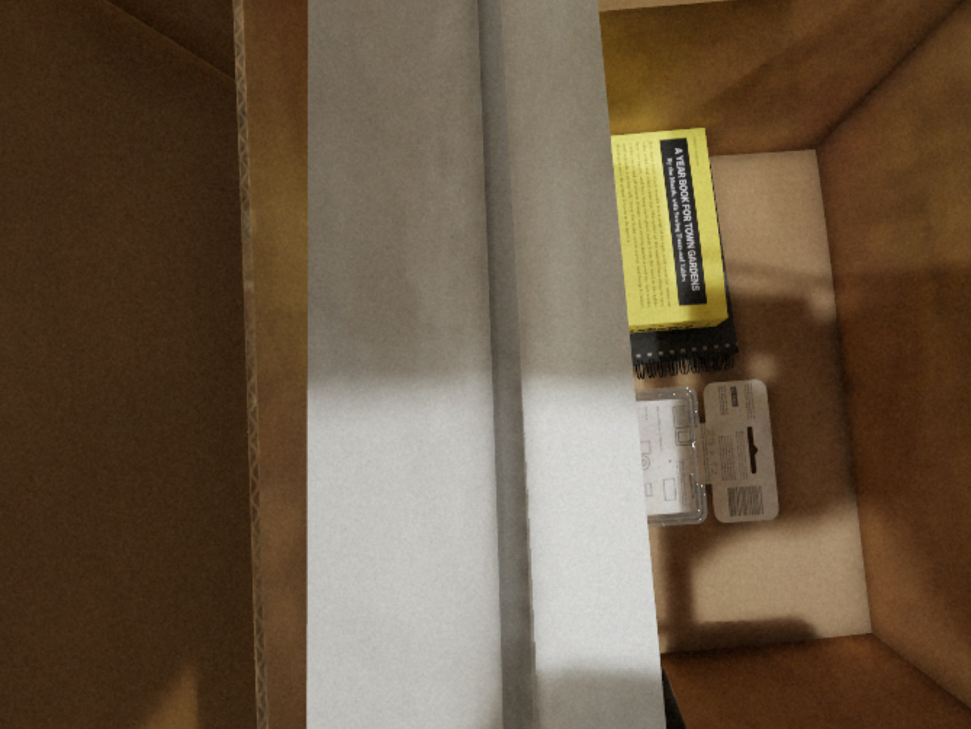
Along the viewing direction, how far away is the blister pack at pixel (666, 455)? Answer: 0.367 m.
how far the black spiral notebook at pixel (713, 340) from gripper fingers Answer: 0.332 m.
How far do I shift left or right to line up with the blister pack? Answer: Right by 0.094 m.
